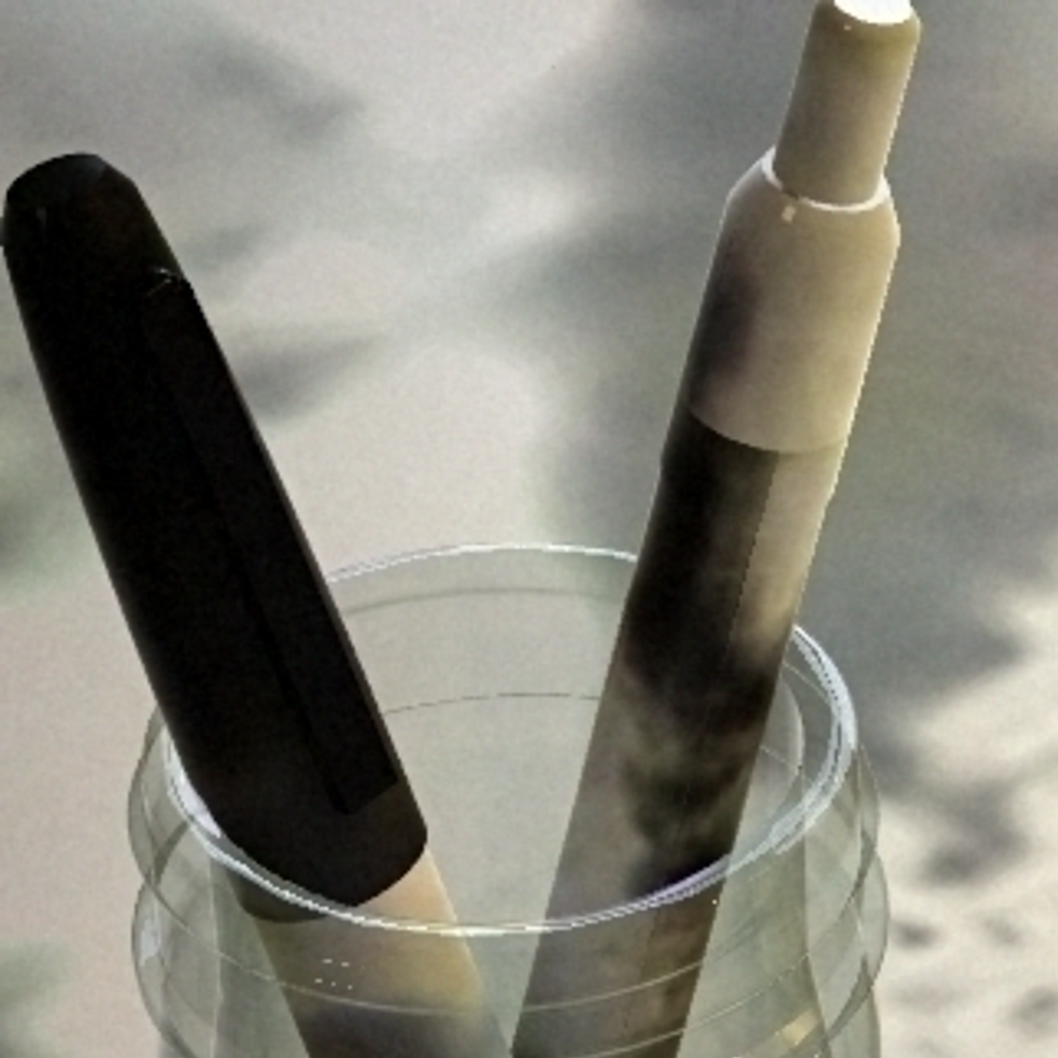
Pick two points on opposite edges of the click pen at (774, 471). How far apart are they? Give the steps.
Actual size ≈ 1.0 cm
Opposite edges: (664, 443), (834, 487)
Apparent size = √((834 - 664)² + (487 - 443)²) = 176 px
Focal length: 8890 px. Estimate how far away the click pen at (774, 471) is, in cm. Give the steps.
Depth = focal length · actual size / apparent size = 8890 · 1.0 / 176 = 50.5 cm
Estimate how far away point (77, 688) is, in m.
0.713
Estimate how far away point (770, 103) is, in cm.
77.9
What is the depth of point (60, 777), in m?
0.704
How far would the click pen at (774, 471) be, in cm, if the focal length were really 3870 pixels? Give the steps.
Depth = focal length · actual size / apparent size = 3870 · 1.0 / 176 = 22.0 cm
